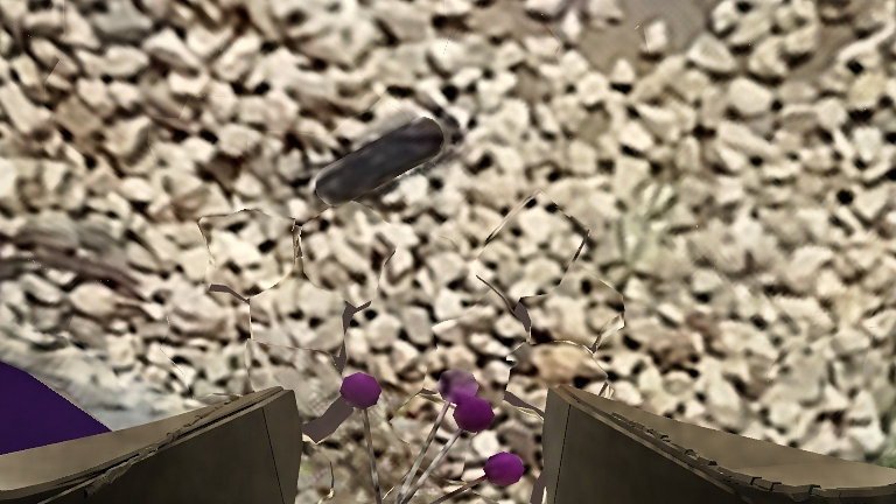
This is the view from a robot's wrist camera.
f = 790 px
### How far must the arm move sideways so the gripper is aligned with the spot at pixel (130,99)?
Options: 4cm to the left | 4cm to the right
4cm to the left

### Distance the end effector must still advance to come level with the spot at pixel (741,137)?
Options: 2cm | 4cm
2cm

### Should the TCP slide left or right to align with the spot at pixel (698,48)?
Options: right | left
right

### Does the direction the gripper faces take it within 2.4cm of the spot at pixel (741,137)?
Options: Yes | No
No

